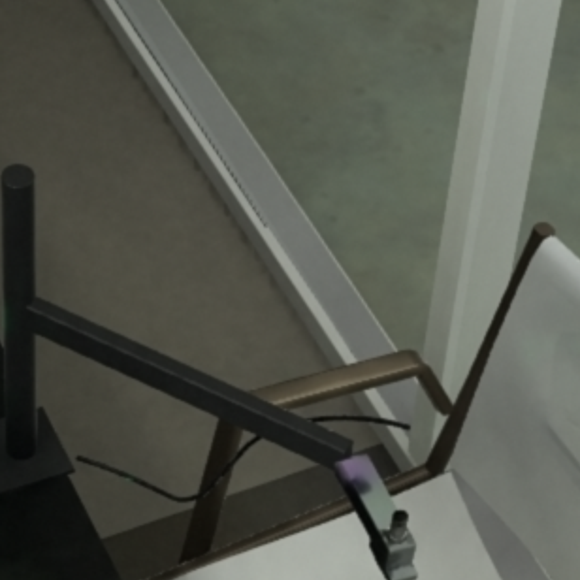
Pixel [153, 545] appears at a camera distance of 3.7 meters.
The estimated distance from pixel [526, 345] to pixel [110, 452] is 0.9 meters.
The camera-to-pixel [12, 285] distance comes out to 2.5 meters.
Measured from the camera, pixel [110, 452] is 3.8 meters away.
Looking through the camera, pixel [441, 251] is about 3.5 meters away.
